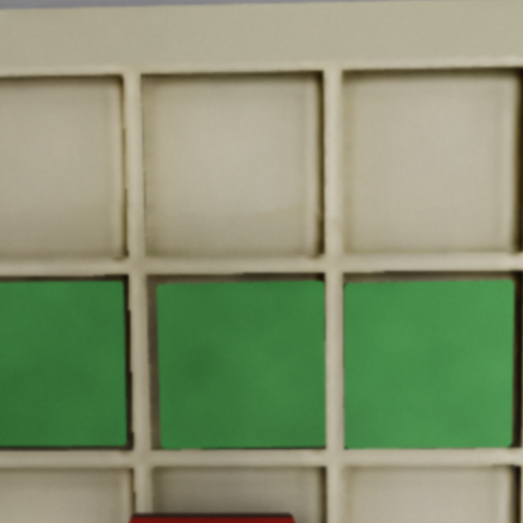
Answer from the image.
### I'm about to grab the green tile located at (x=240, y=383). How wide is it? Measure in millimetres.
about 25 mm

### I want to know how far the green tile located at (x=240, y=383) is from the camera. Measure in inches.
about 5.0 in

